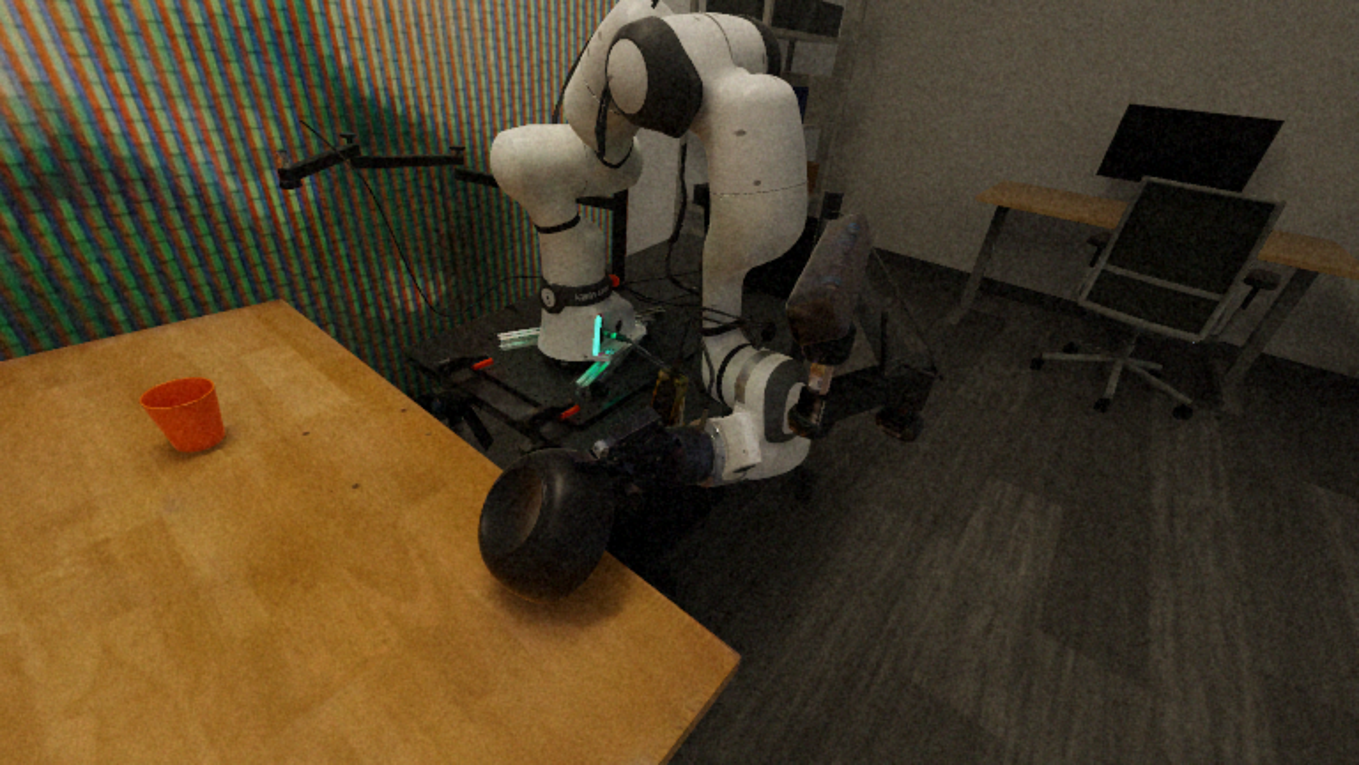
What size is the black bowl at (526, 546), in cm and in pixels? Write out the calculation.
Actual size ≈ 14.2 cm
Edge pixels: (511, 591), (574, 466)
Apparent size = √((574 - 511)² + (591 - 466)²) = 140 px
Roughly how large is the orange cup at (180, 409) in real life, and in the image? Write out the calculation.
Actual size ≈ 10.4 cm
Edge pixels: (173, 379), (190, 451)
Apparent size = √((190 - 173)² + (451 - 379)²) = 74 px
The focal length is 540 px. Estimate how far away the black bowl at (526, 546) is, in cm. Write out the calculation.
Depth = focal length · actual size / apparent size = 540 · 14.2 / 140 = 54.8 cm
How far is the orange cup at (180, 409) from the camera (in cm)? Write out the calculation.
Depth = focal length · actual size / apparent size = 540 · 10.4 / 74 = 75.9 cm
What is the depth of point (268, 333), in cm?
104.0
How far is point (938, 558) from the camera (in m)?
1.660
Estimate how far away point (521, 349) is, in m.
1.069
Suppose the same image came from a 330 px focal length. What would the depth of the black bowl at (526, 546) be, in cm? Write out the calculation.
Depth = focal length · actual size / apparent size = 330 · 14.2 / 140 = 33.5 cm
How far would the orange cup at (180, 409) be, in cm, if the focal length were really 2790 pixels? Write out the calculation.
Depth = focal length · actual size / apparent size = 2790 · 10.4 / 74 = 392.1 cm
